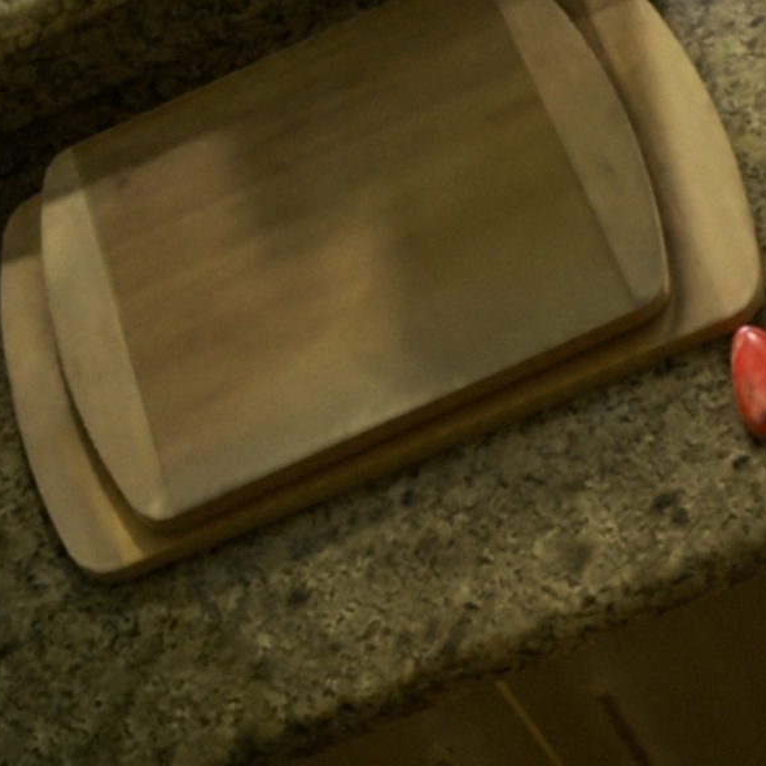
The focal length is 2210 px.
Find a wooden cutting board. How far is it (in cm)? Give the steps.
Position in the image: (227, 305)
Endpoints: (62, 364), (624, 113)
Size in the image = sqrt((624 - 62)^2 + (364 - 113)^2) = 616 px
True size ≈ 36.5 cm
Distance from the camera = focal length * true size / size in the image = 2210 * 36.5 / 616 = 130.9 cm
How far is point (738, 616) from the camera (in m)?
1.315
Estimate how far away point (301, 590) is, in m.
1.230
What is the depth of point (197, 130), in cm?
138.2
